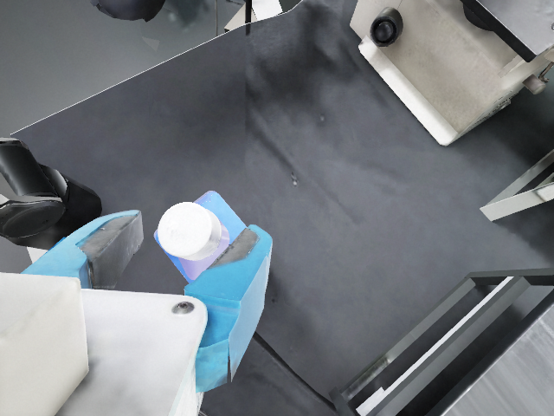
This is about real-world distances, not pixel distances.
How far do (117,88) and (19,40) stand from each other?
1486 mm

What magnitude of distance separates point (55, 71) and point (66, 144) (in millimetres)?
1274

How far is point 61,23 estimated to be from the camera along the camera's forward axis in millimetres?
1377

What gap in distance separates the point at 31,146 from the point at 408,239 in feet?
1.854

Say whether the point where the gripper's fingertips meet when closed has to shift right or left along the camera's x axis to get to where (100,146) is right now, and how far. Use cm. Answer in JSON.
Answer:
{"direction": "left", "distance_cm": 20.8}

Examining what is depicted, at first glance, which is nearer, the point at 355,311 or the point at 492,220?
the point at 355,311

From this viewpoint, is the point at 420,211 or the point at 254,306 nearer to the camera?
the point at 254,306

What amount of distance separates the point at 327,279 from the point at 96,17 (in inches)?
69.26

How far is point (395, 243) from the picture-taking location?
15.15 inches

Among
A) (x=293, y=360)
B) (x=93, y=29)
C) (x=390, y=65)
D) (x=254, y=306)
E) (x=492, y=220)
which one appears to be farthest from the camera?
(x=93, y=29)

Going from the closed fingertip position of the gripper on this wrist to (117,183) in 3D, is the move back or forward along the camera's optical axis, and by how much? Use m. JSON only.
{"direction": "forward", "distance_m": 0.203}

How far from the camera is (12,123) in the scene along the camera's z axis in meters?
1.230

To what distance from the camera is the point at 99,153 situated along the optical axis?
1.349 feet

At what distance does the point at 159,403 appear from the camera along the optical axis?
0.064m

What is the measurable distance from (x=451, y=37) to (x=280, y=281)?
37.7 centimetres

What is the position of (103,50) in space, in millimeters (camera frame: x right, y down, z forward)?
(-841, -761, 1340)

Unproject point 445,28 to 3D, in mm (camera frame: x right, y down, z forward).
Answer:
(211, -225, 346)

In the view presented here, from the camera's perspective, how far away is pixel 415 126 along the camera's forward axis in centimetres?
43.5

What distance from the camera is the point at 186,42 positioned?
136.1cm

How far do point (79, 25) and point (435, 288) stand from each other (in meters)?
1.863

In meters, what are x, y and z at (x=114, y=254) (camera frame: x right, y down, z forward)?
(-0.086, 0.025, 0.147)

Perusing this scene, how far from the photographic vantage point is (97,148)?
0.413m

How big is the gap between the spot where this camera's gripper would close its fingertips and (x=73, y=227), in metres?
0.257

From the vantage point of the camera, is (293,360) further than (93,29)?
No

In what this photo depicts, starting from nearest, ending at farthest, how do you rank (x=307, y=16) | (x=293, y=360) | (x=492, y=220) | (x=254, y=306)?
1. (x=254, y=306)
2. (x=293, y=360)
3. (x=492, y=220)
4. (x=307, y=16)

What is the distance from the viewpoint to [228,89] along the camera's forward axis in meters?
0.444

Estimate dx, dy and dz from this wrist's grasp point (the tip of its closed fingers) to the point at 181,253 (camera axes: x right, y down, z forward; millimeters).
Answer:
(-9, 14, -9)
